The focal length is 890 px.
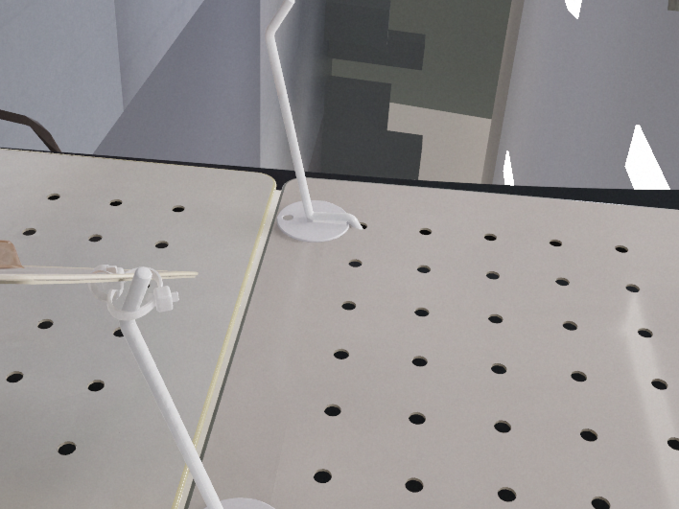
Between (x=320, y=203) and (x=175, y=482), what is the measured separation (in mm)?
169

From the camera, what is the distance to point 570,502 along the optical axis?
0.275m

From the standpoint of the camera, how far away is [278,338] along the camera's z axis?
33.4 cm

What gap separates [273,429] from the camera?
0.296m

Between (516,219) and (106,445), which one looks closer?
(106,445)

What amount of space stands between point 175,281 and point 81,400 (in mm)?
72

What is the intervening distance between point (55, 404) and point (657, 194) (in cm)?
38.6

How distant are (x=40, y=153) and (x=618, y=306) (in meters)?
0.282

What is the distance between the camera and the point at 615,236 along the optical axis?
0.400 m

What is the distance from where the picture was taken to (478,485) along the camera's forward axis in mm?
279

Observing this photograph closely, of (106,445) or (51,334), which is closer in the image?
(106,445)

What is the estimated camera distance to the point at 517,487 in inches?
10.98

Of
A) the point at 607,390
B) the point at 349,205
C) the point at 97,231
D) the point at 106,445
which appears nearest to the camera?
the point at 106,445

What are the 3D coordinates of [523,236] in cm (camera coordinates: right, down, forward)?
(8.2, -0.8, 39.7)

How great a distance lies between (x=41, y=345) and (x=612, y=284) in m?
0.229

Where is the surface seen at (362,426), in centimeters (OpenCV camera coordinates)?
(0.8, 5.8, 29.8)

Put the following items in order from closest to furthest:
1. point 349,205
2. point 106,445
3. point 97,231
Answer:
point 106,445 → point 97,231 → point 349,205

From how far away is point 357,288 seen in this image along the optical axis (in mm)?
361

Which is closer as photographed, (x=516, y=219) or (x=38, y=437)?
(x=38, y=437)

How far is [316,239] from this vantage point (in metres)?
0.387

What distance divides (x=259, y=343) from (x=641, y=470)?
140 millimetres

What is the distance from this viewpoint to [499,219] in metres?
0.408

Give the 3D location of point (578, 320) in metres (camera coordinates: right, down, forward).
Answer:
(0.094, 0.026, 0.349)
